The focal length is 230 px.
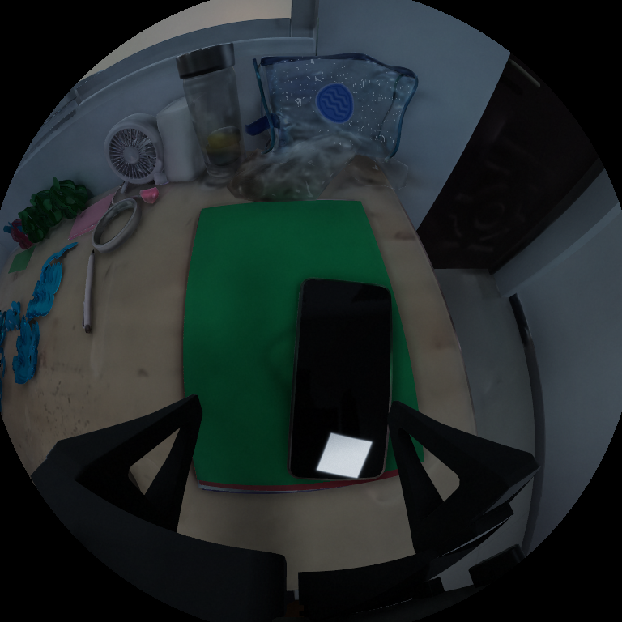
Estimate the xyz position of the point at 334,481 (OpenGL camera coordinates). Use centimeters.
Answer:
(1.9, -13.8, -14.5)

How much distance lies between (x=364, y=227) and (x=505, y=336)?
1.326 metres

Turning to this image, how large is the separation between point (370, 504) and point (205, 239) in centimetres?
31.2

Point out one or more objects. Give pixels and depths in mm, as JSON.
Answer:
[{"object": "green ornament", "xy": [80, 202], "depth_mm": 244}, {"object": "clear zip bag", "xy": [302, 95], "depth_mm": 168}, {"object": "clear bottle", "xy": [220, 151], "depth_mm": 222}, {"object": "black rectangular slab", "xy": [334, 329], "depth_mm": 175}, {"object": "tape roll", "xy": [136, 215], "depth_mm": 229}, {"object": "crumpled clear bag", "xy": [293, 171], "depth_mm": 228}]

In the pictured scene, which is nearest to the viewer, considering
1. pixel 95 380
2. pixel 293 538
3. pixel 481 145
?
pixel 293 538

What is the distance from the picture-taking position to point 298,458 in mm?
145

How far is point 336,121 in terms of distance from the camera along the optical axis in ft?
0.617

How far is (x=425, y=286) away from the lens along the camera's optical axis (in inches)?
8.68

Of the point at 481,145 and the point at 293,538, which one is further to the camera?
the point at 481,145

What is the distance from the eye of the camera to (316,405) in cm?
15.8

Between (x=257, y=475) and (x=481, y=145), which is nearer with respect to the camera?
(x=257, y=475)

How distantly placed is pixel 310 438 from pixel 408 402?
89 mm

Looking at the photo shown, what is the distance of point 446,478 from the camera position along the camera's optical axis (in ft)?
0.486

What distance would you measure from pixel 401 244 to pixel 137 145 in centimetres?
40.2

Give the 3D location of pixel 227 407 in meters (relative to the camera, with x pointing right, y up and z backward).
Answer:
(-0.068, -0.079, -0.163)

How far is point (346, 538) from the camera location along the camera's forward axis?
5.00 inches

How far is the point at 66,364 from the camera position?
0.529 ft

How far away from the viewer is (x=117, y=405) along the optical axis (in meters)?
0.157
